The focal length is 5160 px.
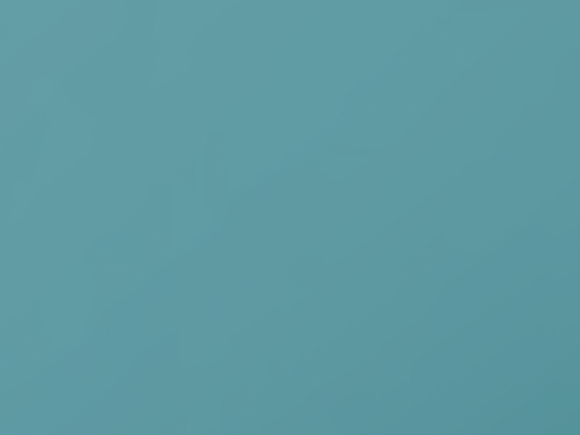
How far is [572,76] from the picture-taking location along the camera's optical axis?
0.328 meters

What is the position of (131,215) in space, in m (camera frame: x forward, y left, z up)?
(0.360, 0.011, 0.000)

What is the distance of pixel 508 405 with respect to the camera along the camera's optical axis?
1.115 ft

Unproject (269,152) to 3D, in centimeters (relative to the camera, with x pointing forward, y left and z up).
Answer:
(34.9, 0.1, 0.4)

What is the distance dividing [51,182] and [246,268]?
19mm

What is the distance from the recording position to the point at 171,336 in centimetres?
36.1

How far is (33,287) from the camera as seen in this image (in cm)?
36.9

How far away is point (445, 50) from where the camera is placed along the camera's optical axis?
33.5 centimetres

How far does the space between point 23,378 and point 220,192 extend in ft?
0.090

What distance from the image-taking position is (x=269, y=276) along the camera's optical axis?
0.352 meters

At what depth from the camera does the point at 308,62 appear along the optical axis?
0.344 meters

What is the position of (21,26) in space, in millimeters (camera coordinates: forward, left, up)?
(363, 19, 13)

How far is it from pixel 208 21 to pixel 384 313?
2.3cm

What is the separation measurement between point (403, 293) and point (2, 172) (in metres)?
0.038

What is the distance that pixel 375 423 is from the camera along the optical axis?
0.349 metres

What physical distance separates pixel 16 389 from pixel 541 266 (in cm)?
5.4

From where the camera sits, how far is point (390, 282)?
0.344 metres
